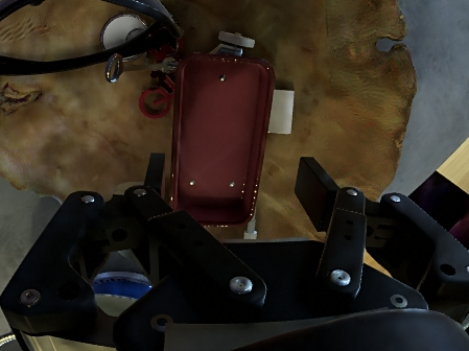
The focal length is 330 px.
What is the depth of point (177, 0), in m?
0.18
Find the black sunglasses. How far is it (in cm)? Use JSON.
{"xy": [145, 0], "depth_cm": 16.2}
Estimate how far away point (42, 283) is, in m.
0.07
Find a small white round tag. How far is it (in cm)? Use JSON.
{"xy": [118, 29], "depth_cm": 18.9}
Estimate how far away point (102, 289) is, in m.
0.26
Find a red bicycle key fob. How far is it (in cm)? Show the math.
Location: (168, 97)
Endpoints: (144, 89), (171, 98)
Apparent span = √((171 - 144)² + (98 - 89)²) = 28 px
True span ≈ 1.7 cm
Depth = focal length · true span / apparent span = 330 · 1.7 / 28 = 20.0 cm
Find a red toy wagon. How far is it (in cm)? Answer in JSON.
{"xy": [202, 159], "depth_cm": 19.6}
